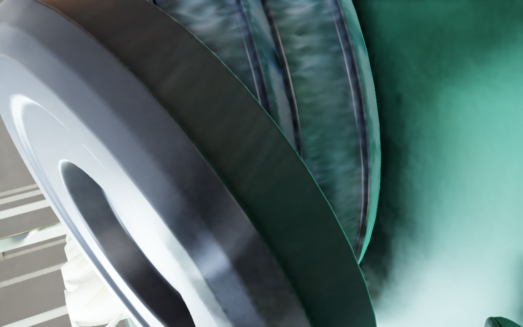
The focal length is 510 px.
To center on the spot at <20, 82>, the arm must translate left.
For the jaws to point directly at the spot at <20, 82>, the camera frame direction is up.
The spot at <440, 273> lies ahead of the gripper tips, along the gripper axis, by 26 millimeters.
